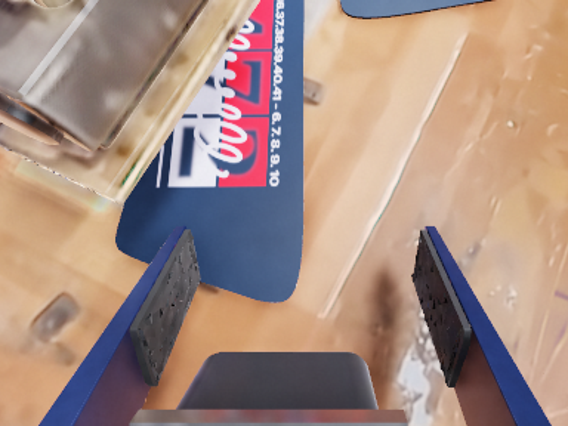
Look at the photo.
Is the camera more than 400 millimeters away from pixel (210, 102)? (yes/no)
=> no
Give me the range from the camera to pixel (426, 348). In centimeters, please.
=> The camera is 16.4 centimeters from pixel (426, 348).
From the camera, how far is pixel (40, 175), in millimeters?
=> It's about 202 millimeters away.
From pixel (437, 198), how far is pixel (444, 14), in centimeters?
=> approx 11.1 centimeters
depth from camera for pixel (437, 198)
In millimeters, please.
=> Close to 181 millimeters.
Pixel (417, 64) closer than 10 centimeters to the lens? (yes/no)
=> no
